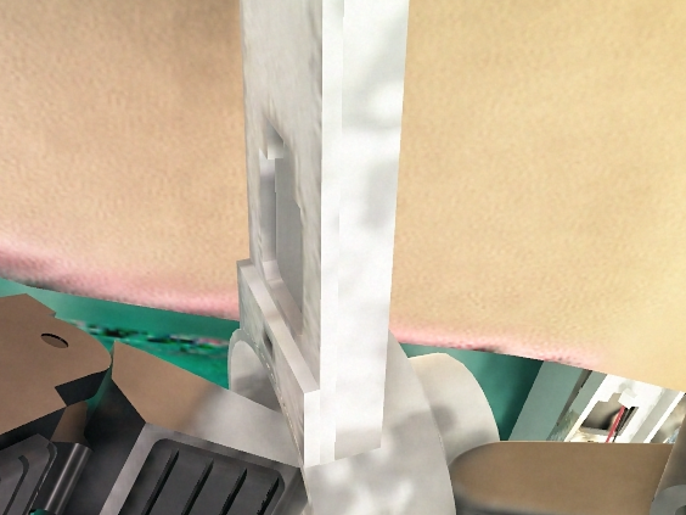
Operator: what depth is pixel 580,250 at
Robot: 16.6 centimetres
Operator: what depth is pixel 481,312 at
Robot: 17.9 centimetres
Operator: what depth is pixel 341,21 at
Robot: 6.2 centimetres
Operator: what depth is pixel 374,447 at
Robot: 8.8 centimetres
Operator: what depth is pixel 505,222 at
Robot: 16.2 centimetres
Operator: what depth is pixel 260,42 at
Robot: 7.7 centimetres
